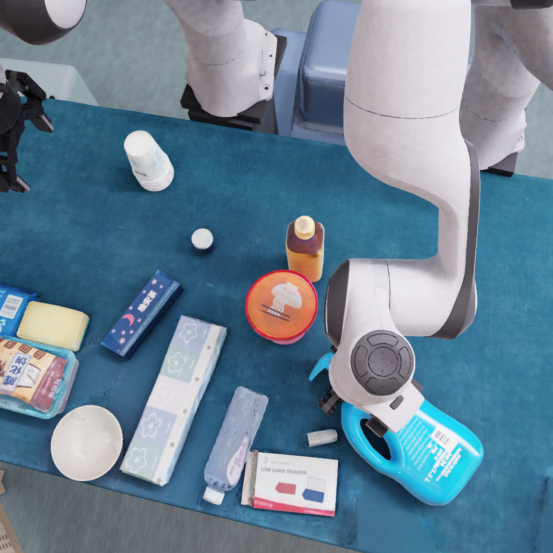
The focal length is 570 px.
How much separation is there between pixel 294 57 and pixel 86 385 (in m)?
1.09

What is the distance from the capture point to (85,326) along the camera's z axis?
103.7 cm

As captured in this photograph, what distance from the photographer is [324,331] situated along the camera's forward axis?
101.4cm

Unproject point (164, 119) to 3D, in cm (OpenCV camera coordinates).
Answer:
(-23.1, -32.6, 117.0)

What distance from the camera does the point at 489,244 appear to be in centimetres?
104.2

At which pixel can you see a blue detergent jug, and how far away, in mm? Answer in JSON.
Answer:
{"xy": [426, 439], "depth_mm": 877}

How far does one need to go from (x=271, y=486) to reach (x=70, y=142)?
0.79 metres

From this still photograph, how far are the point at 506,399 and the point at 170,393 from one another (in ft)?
1.86

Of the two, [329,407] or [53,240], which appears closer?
[329,407]

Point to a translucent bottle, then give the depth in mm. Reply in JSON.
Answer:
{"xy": [250, 419], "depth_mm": 922}

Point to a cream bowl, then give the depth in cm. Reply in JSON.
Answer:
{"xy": [95, 445], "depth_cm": 97.5}

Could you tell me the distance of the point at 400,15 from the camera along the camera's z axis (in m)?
0.46

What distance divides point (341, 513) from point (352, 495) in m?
0.03

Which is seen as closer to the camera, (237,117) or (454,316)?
(454,316)

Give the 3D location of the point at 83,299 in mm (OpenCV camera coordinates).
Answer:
(-361, 44, 1062)

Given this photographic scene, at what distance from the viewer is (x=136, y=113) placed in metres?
1.18

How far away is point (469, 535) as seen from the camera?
899 millimetres

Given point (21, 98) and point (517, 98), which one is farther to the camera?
point (21, 98)

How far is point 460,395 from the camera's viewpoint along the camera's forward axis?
0.96m

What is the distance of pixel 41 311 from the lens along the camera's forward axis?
1029mm
